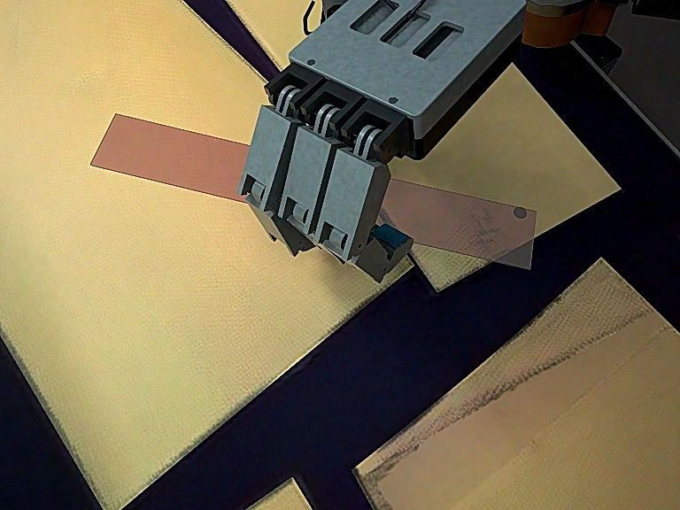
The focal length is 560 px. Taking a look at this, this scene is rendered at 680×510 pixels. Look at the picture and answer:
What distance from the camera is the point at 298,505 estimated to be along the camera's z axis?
385 millimetres

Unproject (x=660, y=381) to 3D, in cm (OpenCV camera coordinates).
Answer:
(24.6, 9.7, 42.7)

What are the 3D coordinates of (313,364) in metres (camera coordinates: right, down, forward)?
(-0.020, 0.084, 0.429)

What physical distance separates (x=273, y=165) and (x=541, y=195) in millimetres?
264

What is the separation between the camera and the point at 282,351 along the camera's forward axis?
1.408ft

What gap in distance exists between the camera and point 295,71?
0.34 meters

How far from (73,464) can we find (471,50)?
38.1 cm

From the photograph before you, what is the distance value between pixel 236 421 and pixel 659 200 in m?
0.41

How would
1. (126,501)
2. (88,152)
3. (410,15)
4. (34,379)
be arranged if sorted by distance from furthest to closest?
(88,152) > (34,379) > (126,501) > (410,15)

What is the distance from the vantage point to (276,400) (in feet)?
1.37

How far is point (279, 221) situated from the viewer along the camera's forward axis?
1.229ft

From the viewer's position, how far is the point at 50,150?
49.7cm

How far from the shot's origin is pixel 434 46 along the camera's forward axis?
349mm

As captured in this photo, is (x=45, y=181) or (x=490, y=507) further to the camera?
(x=45, y=181)

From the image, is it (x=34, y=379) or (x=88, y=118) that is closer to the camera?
(x=34, y=379)

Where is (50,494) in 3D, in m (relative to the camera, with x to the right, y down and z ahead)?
(-0.200, 0.165, 0.386)

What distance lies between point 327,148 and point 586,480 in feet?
0.97

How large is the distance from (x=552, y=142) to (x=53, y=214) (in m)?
0.45

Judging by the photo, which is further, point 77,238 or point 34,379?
point 77,238

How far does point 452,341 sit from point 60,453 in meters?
0.30

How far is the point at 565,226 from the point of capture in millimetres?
486

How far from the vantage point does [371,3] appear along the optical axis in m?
0.36

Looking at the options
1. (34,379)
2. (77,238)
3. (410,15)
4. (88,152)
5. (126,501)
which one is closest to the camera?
(410,15)
